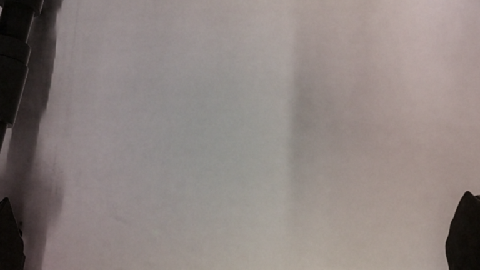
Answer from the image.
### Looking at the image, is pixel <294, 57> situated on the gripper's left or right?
Looks like right.

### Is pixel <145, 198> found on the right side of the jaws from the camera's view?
Nope

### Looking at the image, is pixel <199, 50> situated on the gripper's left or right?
Left, as far as I can tell.

